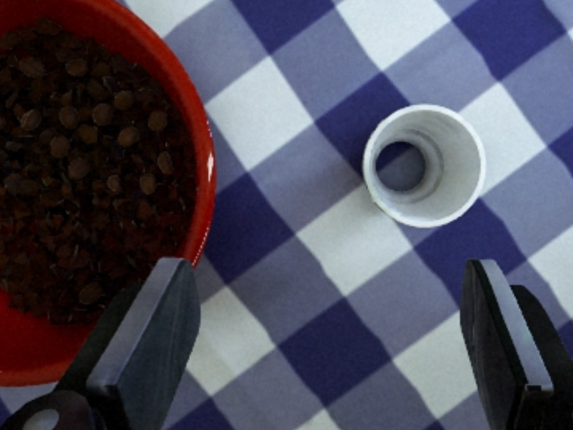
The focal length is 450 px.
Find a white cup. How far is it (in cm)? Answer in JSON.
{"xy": [452, 137], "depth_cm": 18.4}
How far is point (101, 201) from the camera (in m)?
0.21
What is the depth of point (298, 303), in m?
0.23
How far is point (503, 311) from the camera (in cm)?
8.9
